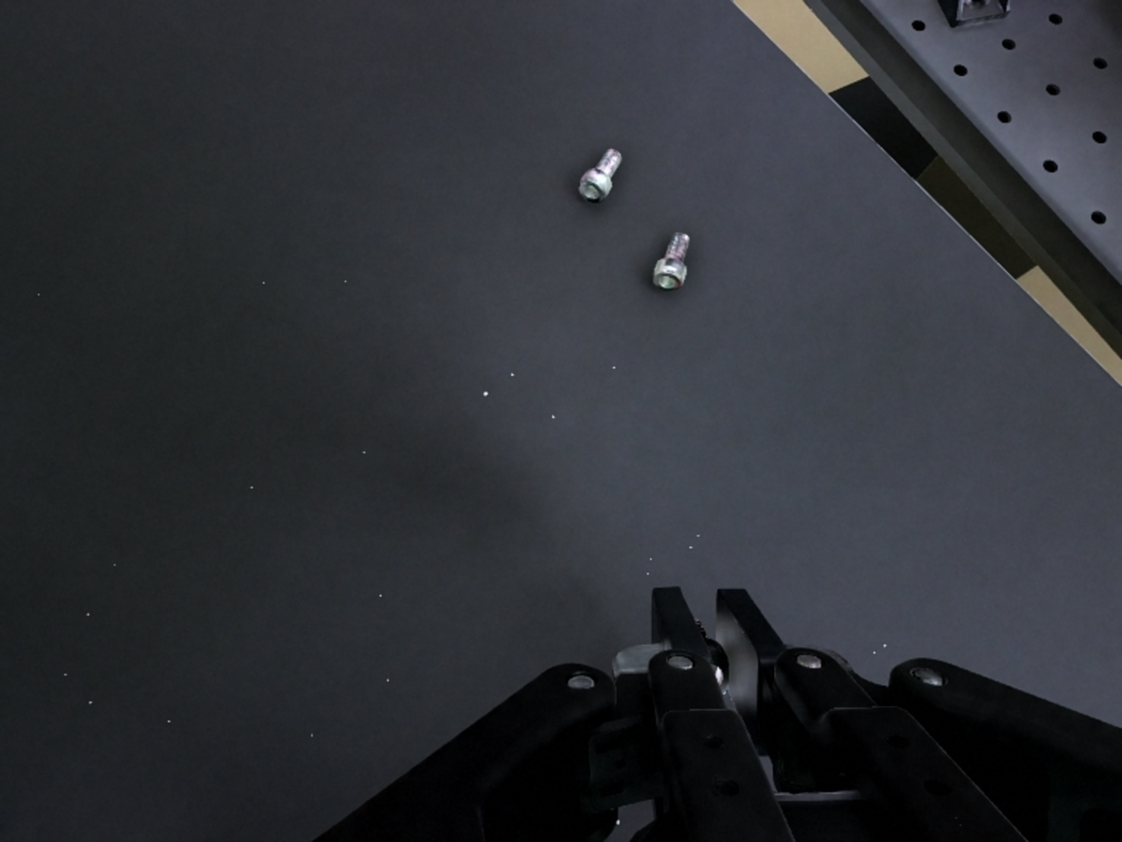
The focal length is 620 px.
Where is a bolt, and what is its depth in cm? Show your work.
Pixel: (602, 174)
Endpoints: (587, 200), (613, 149)
Size in pixels = √((613 - 587)² + (200 - 149)²) = 57 px
Actual size ≈ 2.6 cm
Depth = focal length · actual size / size in pixels = 620 · 2.6 / 57 = 28.3 cm
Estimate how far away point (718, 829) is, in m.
0.070
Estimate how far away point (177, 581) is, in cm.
22.7
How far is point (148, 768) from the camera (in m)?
0.211
